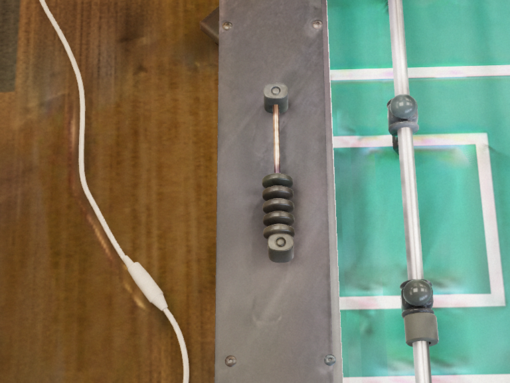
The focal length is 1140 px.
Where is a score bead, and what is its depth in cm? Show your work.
Location: (271, 229)
Endpoints: (262, 232), (294, 229)
Span in the image = √((294 − 262)² + (232 − 229)²) = 32 px
Actual span ≈ 3.0 cm
Distance from the camera = focal length × actual span ÷ span in the image = 1140 × 3.0 ÷ 32 = 106.9 cm
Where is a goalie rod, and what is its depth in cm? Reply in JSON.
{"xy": [399, 128], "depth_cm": 120.2}
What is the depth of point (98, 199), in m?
2.087
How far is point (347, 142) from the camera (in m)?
1.287
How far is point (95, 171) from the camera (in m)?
2.111
